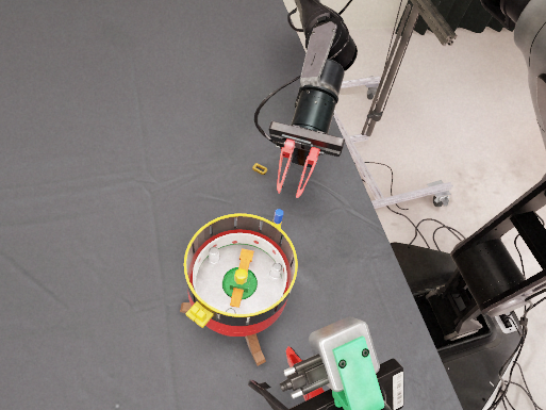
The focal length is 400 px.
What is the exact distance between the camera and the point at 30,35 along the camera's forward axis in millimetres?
1002

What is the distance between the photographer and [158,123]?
0.896 m

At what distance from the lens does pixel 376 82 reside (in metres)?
2.338

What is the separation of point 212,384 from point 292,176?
43.6 cm

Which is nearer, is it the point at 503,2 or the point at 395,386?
the point at 395,386

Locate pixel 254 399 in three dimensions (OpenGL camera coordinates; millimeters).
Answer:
(-27, -300, -613)

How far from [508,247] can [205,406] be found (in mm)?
1850

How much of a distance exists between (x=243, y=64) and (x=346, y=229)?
0.525 metres

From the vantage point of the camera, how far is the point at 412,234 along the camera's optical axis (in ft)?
6.296

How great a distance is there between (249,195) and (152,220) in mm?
193

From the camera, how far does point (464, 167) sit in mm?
2201

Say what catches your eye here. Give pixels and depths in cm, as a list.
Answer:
- green stepped disc [232, 279]: 56.1 cm
- white ring band [254, 242]: 59.5 cm
- curved wall [204, 317]: 47.6 cm

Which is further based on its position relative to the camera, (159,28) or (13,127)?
(159,28)

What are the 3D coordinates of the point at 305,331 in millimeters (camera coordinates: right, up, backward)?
(57, -217, -678)

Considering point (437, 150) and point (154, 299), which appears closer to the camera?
point (154, 299)

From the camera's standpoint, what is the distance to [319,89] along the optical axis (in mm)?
576

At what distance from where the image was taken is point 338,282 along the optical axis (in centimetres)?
73.3

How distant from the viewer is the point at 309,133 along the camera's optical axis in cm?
56.6
